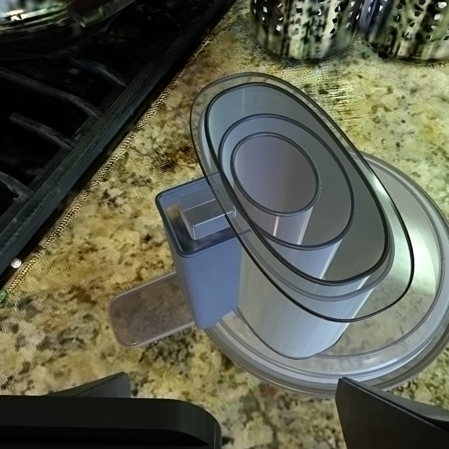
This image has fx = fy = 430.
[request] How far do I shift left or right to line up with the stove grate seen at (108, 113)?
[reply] Something like 11.9 cm to the left.
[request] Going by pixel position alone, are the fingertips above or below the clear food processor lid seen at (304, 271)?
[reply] The fingertips appear below the clear food processor lid seen at (304, 271) in the photo.
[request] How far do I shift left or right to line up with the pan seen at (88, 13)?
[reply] Something like 10.5 cm to the left.
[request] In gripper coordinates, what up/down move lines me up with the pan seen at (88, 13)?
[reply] It's 10.2 cm up.
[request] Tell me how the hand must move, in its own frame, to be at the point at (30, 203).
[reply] You'd move 16.8 cm to the left, 3.6 cm down and 20.7 cm forward.
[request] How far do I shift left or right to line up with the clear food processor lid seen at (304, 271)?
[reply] Something like 3.0 cm to the right.
